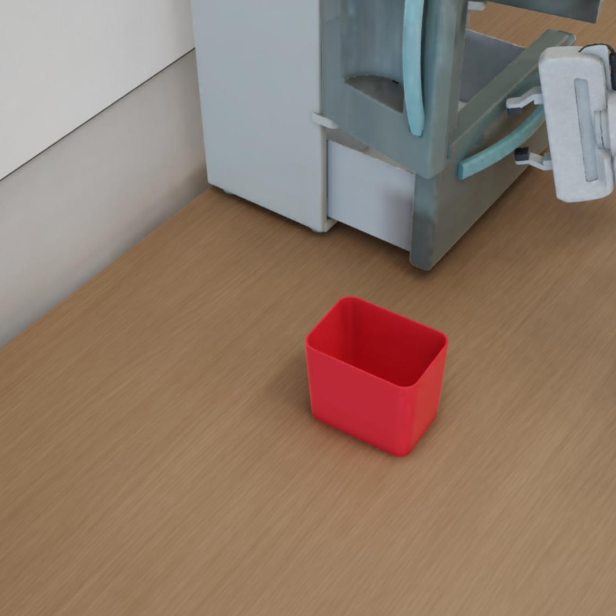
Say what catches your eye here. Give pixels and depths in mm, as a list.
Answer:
- red tub (389, 407): 1174 mm

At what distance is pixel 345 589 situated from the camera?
110.6cm

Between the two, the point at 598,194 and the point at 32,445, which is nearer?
the point at 32,445

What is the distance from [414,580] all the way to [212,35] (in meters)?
0.707

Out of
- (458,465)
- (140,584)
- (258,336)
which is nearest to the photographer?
(140,584)

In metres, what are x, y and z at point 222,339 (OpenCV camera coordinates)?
(-0.105, 0.039, 1.364)

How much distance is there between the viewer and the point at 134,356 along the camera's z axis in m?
1.348

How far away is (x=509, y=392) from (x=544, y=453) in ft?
0.309

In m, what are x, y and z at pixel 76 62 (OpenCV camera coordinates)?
(-0.274, -0.290, 1.324)

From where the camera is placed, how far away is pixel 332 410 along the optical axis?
123.8cm

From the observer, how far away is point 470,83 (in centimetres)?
165.0

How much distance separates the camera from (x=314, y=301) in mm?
1410

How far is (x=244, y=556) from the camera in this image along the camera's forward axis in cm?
113.7

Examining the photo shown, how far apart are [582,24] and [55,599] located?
1.311 metres

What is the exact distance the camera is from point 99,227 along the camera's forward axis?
149.3 centimetres

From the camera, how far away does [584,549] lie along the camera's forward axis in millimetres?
1135

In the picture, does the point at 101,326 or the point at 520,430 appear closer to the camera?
the point at 520,430

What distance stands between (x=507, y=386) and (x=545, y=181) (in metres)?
0.402
